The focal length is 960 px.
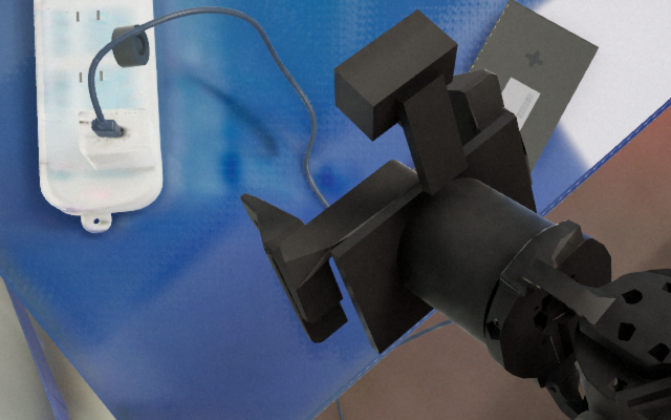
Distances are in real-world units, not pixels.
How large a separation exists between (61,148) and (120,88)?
5.5 centimetres

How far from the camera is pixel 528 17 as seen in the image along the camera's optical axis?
66.2 centimetres

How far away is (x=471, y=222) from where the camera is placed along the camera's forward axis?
1.262ft

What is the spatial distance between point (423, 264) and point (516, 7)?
1.071 feet

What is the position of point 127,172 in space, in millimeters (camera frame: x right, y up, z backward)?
(-136, 24, -625)

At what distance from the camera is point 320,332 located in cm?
44.4

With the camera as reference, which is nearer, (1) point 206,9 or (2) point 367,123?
(2) point 367,123

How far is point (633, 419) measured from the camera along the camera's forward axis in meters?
0.31

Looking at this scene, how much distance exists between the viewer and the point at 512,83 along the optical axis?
0.65 meters

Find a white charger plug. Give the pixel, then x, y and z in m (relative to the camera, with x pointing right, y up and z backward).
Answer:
(134, 131), at (-0.120, 0.047, -0.575)

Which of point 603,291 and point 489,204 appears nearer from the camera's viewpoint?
point 603,291

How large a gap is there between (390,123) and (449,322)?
1.261ft

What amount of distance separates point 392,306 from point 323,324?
40 mm

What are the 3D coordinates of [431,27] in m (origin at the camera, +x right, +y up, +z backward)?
(0.036, 0.068, -0.361)

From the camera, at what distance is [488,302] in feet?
1.21

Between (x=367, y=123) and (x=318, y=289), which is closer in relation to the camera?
(x=367, y=123)

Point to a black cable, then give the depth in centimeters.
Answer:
(127, 40), 52.6 centimeters

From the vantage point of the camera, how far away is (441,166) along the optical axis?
14.88 inches

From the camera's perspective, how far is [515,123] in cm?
41.7
